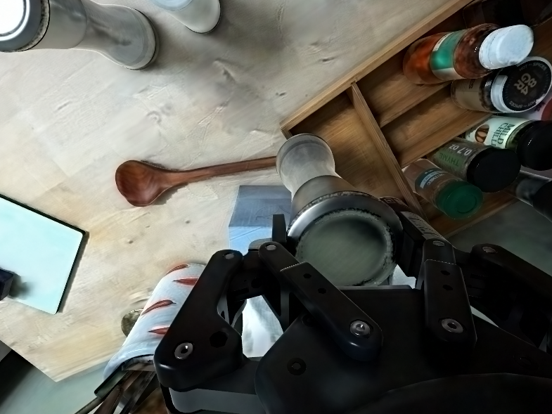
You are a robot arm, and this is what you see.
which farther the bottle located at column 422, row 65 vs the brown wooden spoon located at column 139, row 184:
the brown wooden spoon
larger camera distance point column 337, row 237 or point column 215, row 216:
point column 215, row 216
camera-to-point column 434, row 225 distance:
424mm
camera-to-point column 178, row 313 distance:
89mm
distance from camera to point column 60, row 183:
409mm
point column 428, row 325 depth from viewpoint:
78mm
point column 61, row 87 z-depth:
356mm
